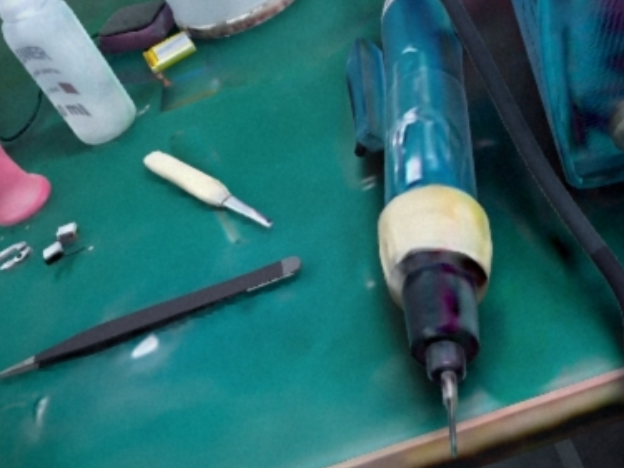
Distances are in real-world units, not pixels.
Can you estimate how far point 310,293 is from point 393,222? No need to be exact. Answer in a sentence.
They're about 6 cm apart.
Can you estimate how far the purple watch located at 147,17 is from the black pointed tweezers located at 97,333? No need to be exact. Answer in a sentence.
They're about 24 cm apart.
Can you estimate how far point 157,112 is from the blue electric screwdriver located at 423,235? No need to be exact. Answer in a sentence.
They're about 23 cm apart.
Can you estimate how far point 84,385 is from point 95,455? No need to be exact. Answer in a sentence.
They're about 3 cm apart.
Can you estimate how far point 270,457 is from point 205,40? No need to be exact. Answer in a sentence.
They're about 28 cm apart.
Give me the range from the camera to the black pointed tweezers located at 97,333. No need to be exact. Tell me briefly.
Looks like 27 cm.
